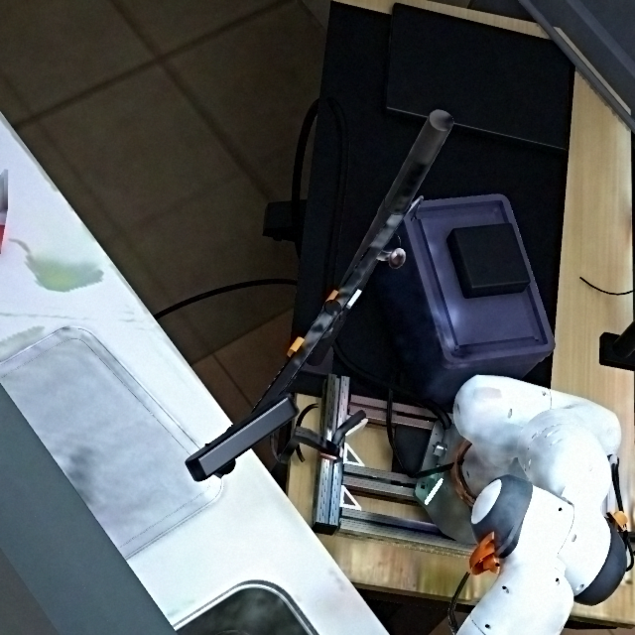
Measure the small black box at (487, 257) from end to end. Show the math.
Physical size ≈ 12.0 cm
Endpoints: (477, 225), (499, 294)
Size in pixels = √((499 - 477)² + (294 - 225)²) = 72 px
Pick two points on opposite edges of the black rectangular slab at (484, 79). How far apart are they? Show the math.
Physical size ≈ 36.1 cm
Endpoints: (388, 57), (568, 99)
Size in pixels = √((568 - 388)² + (99 - 57)²) = 185 px
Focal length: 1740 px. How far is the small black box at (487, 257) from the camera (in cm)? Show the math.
Distance = focal length × physical size / size in pixels = 1740 × 12.0 / 72 = 290.0 cm
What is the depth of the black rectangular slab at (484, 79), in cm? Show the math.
Distance = focal length × physical size / size in pixels = 1740 × 36.1 / 185 = 339.5 cm
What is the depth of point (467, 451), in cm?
273.9
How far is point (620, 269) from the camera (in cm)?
321.4
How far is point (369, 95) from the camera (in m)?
3.259
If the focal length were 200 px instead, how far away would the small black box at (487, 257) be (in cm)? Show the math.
Distance = focal length × physical size / size in pixels = 200 × 12.0 / 72 = 33.3 cm
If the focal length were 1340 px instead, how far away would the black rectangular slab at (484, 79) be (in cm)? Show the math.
Distance = focal length × physical size / size in pixels = 1340 × 36.1 / 185 = 261.5 cm
